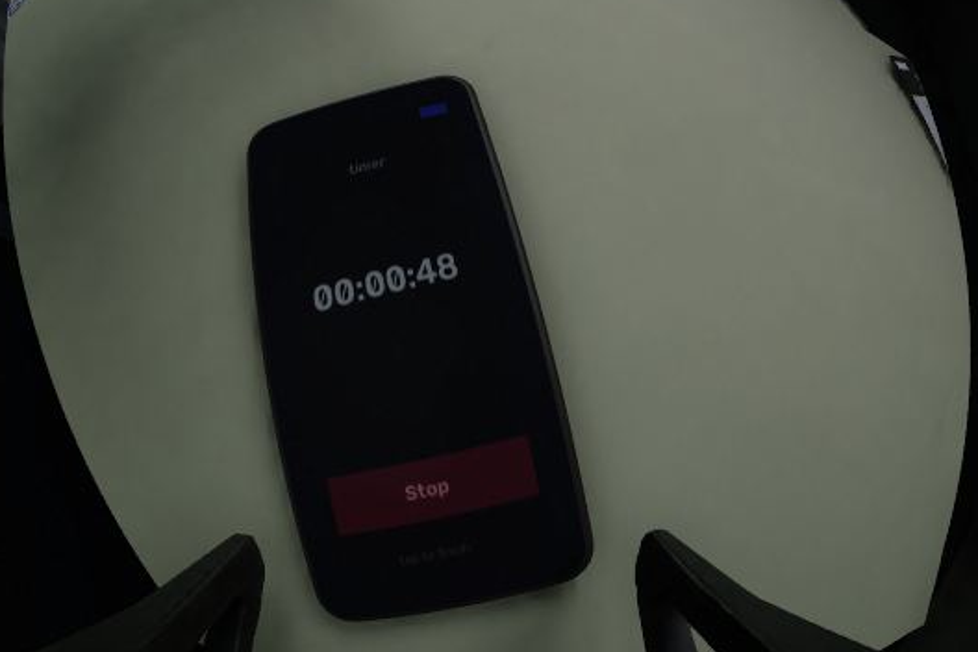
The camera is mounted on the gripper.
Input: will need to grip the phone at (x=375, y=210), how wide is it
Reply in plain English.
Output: The real width of the phone at (x=375, y=210) is roughly 83 mm.
